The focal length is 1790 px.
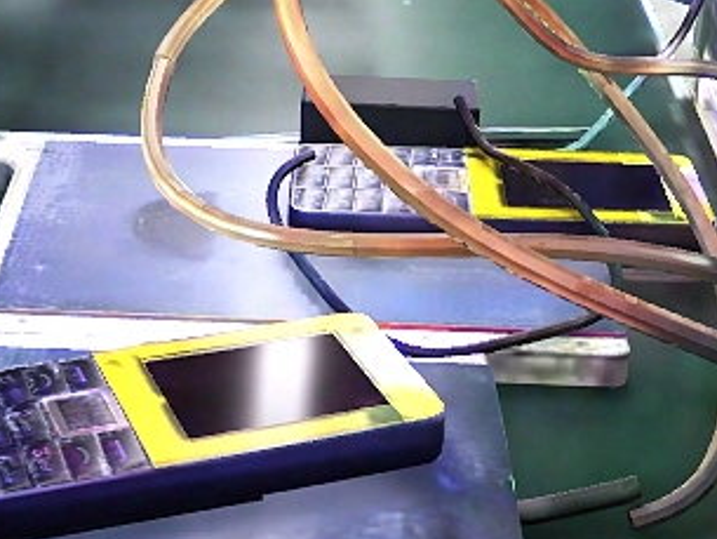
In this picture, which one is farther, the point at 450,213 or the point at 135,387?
the point at 135,387

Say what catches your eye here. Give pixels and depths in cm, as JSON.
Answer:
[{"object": "orange cables", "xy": [156, 81], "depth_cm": 40.8}]

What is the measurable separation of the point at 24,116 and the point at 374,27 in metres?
0.176

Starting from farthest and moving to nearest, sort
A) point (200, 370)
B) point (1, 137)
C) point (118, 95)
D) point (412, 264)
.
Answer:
point (118, 95), point (1, 137), point (412, 264), point (200, 370)

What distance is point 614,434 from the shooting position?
1.563 feet

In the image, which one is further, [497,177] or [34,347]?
[497,177]

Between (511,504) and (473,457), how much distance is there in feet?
0.070

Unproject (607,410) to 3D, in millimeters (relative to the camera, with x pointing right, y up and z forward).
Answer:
(67, -38, 487)

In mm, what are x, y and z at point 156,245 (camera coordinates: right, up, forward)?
(-60, 7, 534)

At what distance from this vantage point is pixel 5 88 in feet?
2.228

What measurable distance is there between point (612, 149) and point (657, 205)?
0.385ft

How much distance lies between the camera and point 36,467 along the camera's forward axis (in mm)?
388

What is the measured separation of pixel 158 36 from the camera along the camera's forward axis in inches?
29.15

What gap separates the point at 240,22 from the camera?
76.2 cm

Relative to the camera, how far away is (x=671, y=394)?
49.7 cm

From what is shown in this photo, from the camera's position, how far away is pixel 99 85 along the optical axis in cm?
68.6

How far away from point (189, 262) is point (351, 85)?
10.3 cm

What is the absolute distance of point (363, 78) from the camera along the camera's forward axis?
0.602m
